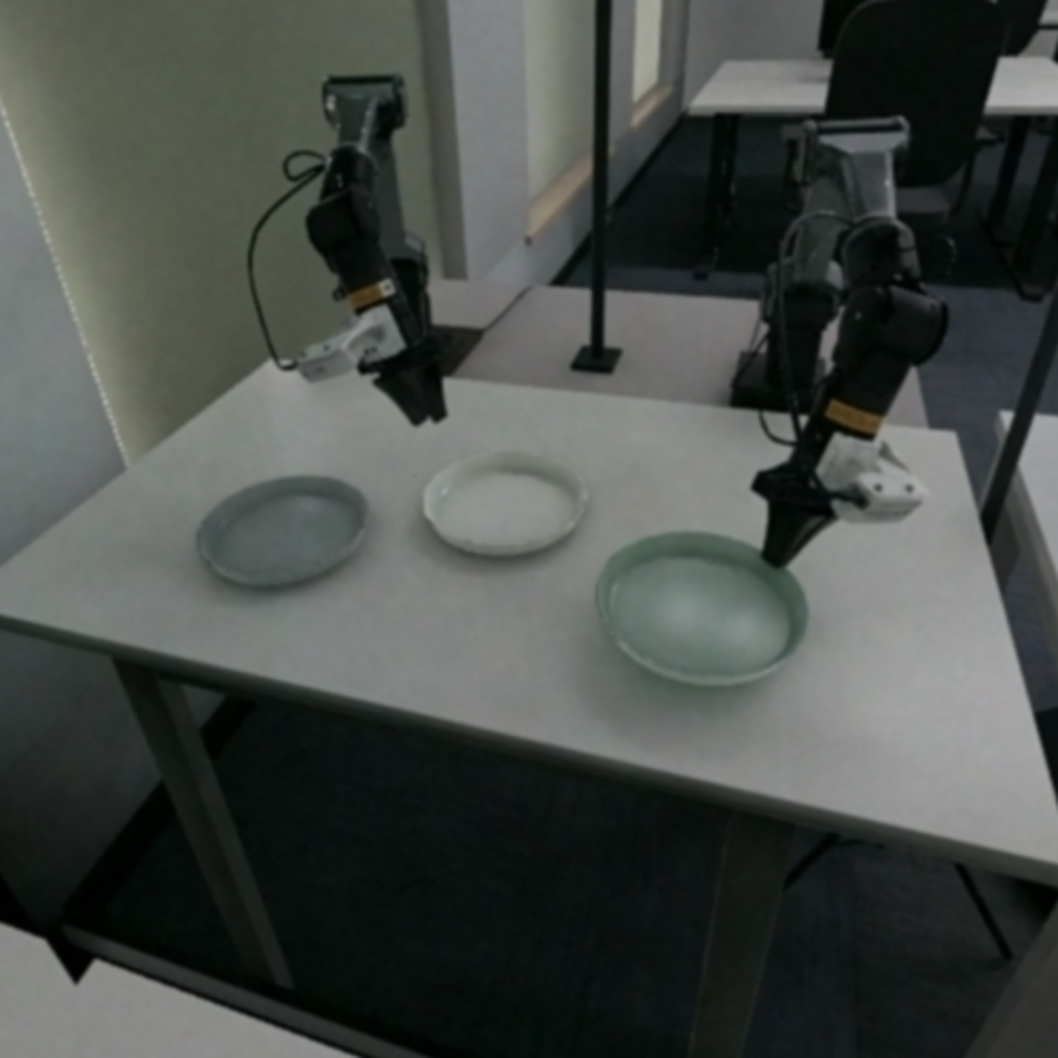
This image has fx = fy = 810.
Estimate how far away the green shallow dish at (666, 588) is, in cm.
70.3
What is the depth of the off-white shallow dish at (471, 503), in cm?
91.5
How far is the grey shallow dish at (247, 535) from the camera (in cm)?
85.7
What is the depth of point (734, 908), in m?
0.71
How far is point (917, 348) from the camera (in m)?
0.65
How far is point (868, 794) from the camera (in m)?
0.60
